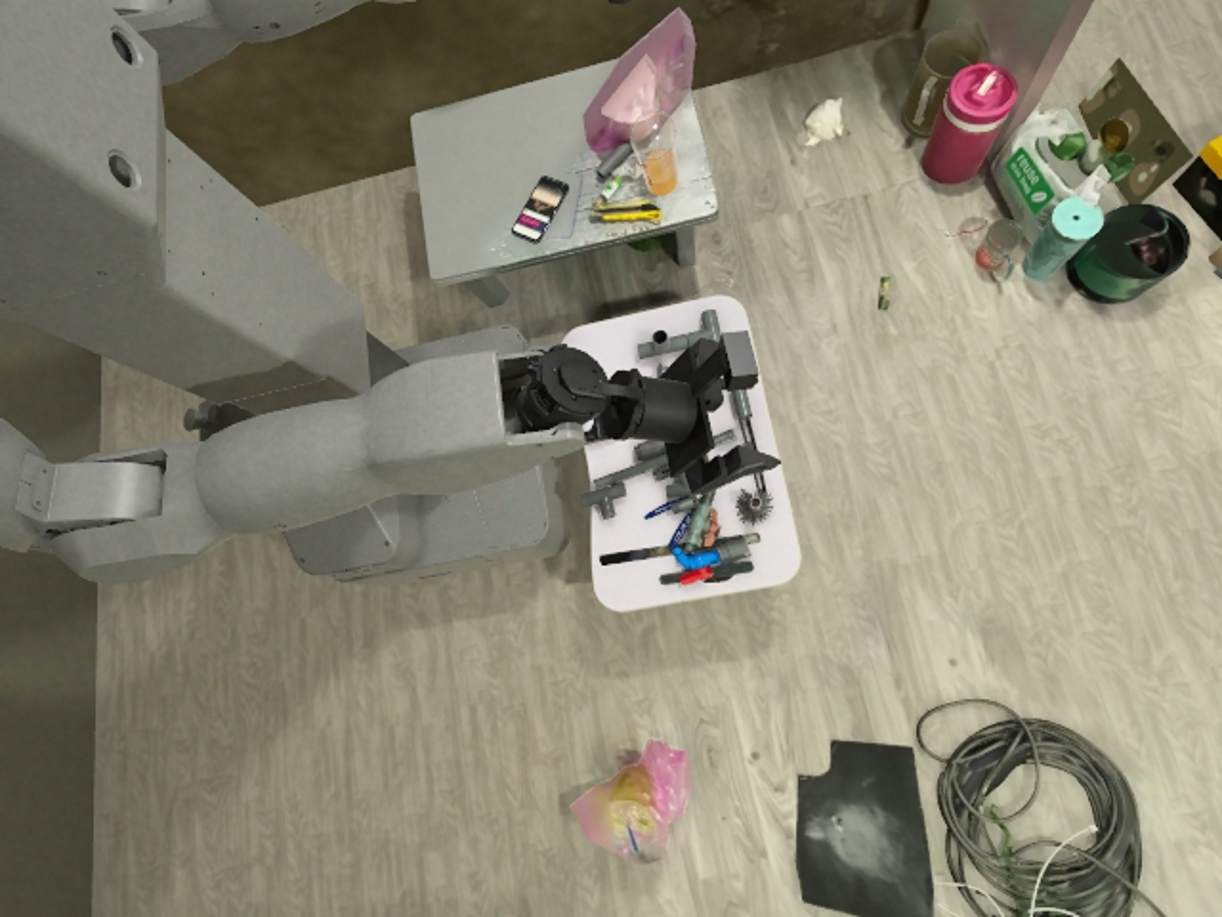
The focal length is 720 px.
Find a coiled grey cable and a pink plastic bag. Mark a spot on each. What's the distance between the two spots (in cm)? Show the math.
Coiled grey cable: at (1079, 883), depth ≈ 136.6 cm
Pink plastic bag: at (636, 835), depth ≈ 142.4 cm
Difference across the image ≈ 83.5 cm
Depth difference = 142.4 − 136.6 = 5.8 cm
Total distance = √(difference across the image² + depth difference²) = √(83.5² + 5.8²) = 83.7 cm
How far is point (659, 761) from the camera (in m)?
1.526
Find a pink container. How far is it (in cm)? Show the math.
Location: (967, 130)
Edges: (939, 109), (994, 137)
Size in the image = √((994 − 939)² + (137 − 109)²) = 62 px
Physical size ≈ 13.4 cm
Distance from the camera = focal length × physical size ÷ size in the image = 720 × 13.4 ÷ 62 = 155.6 cm
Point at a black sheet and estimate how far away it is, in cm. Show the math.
Location: (842, 824)
Edges: (796, 828), (926, 828)
Size in the image = 926 − 796 = 130 px
Physical size ≈ 25.1 cm
Distance from the camera = focal length × physical size ÷ size in the image = 720 × 25.1 ÷ 130 = 139.0 cm
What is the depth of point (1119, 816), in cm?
137.6
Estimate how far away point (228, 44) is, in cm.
82.0
